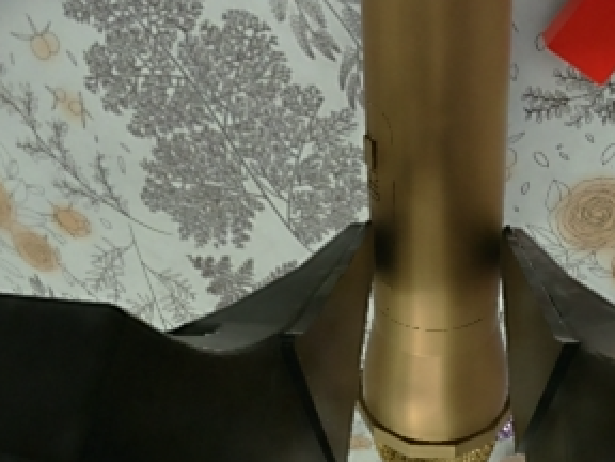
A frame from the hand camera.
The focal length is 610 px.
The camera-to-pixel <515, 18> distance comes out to 7.5 inches.
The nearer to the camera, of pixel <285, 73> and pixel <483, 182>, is pixel <483, 182>.
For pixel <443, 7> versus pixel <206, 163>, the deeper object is pixel <206, 163>.
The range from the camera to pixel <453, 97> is 4.6 inches.
